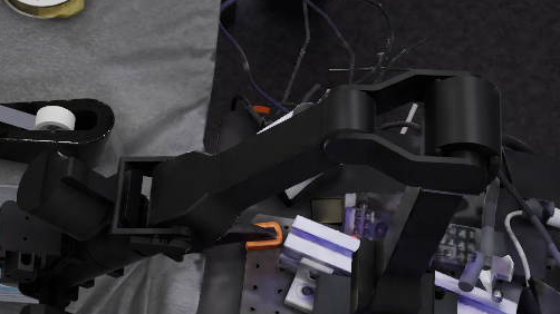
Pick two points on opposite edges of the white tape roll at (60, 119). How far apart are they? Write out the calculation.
Real span: about 4.0 cm
Edges: (35, 119), (74, 119)
Apparent span = 74 - 35 = 39 px
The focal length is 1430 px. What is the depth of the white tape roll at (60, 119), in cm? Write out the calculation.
Depth = focal length * real span / apparent span = 1430 * 4.0 / 39 = 146.7 cm
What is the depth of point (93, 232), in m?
1.197
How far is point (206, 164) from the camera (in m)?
1.158
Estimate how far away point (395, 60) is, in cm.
233.4
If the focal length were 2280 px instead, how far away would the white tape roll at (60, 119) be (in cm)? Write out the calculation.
Depth = focal length * real span / apparent span = 2280 * 4.0 / 39 = 233.8 cm
